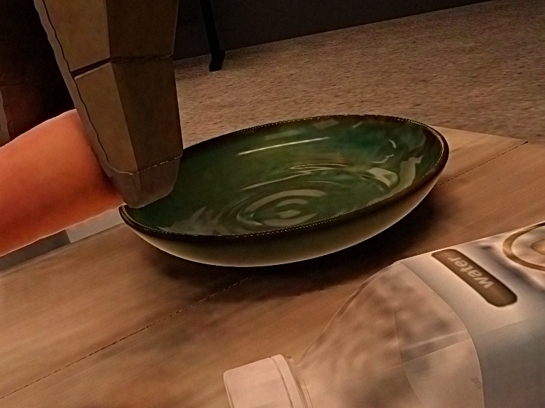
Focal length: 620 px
<question>What distance is the green bowl at pixel [276, 196] from the camera at? Tell me briefly.</question>
<answer>Around 420 millimeters.</answer>
<question>closer to camera: the spot at [214, 346] or the spot at [96, 268]? Tell me briefly.</question>
<answer>The closer one is the spot at [214, 346].</answer>
<question>Give an estimate of the distance between the spot at [107, 301] and the green bowl at pixel [276, 196]. Tell me briefly.</question>
<answer>Approximately 134 millimeters.</answer>
<question>What's the distance from my viewpoint to the spot at [245, 397]? Tell me briefly.</question>
<answer>About 180 millimeters.</answer>
<question>need distance the spot at [51, 130] to the spot at [245, 397]
Tell me briefly.</question>
<answer>I get 108 millimeters.</answer>
